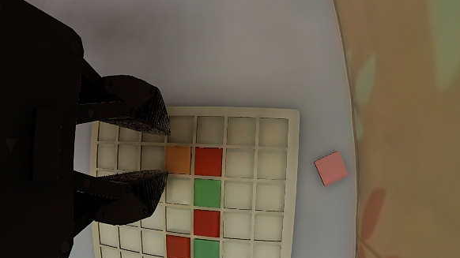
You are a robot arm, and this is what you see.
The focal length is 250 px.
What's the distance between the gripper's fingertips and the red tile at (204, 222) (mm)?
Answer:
Approximately 75 mm.
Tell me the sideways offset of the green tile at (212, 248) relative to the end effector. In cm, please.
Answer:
Just about 3.2 cm to the right.
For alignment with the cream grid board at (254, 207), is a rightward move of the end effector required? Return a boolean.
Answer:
True
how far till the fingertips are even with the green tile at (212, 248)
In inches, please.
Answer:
1.2 in from the fingertips.
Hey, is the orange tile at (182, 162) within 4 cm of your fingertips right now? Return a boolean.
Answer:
True
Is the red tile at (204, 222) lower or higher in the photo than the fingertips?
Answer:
In the photo, the red tile at (204, 222) appears lower than the fingertips.
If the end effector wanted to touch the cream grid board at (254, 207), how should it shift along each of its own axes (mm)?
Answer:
Go 71 mm to the right, 50 mm down and 32 mm forward.
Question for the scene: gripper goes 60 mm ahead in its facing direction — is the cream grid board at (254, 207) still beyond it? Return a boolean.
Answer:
False
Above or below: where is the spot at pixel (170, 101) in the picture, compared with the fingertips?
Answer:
In the picture, the spot at pixel (170, 101) is above the fingertips.
